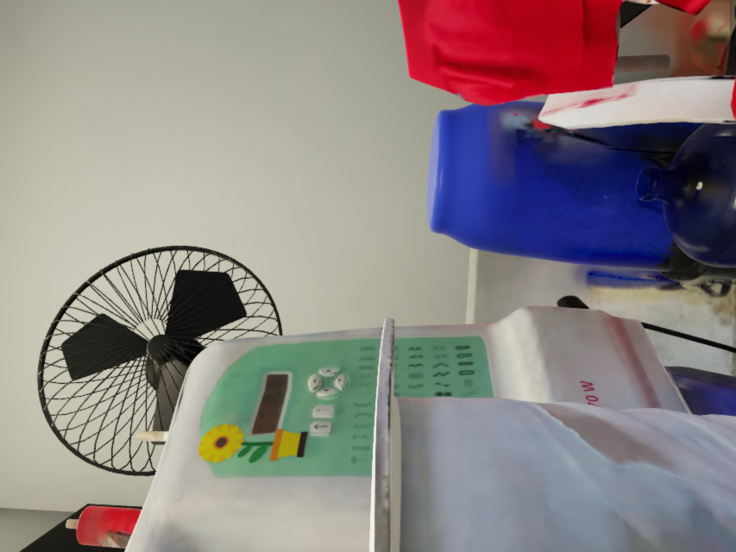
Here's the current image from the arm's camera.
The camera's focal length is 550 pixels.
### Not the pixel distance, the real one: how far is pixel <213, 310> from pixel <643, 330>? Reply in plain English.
81.7 centimetres

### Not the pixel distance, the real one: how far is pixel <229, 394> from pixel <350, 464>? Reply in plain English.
9.5 centimetres

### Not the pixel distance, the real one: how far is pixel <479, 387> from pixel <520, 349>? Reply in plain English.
3.8 centimetres

